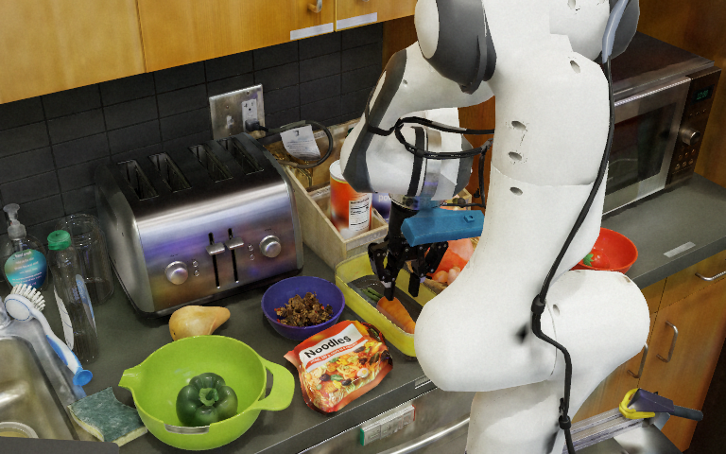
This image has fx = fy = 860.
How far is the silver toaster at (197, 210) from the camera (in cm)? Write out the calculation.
Actual span: about 28.8 cm
Edges: (183, 146), (218, 300)
Span in the image = sqrt((218 - 183)^2 + (300 - 146)^2) = 158 px
Depth = focal length * actual span / span in the image = 860 * 28.8 / 158 = 156.8 cm
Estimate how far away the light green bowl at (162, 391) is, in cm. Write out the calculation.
Actual span: about 19.2 cm
Edges: (145, 426), (259, 355)
Span in the image = sqrt((259 - 145)^2 + (426 - 355)^2) = 134 px
Depth = focal length * actual span / span in the image = 860 * 19.2 / 134 = 123.2 cm
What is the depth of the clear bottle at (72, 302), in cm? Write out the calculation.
Actual span: about 5.0 cm
Edges: (57, 306), (89, 298)
Span in the image = sqrt((89 - 57)^2 + (306 - 298)^2) = 33 px
Depth = focal length * actual span / span in the image = 860 * 5.0 / 33 = 130.3 cm
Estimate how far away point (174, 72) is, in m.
1.540
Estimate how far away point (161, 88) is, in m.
1.540
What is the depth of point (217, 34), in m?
1.210
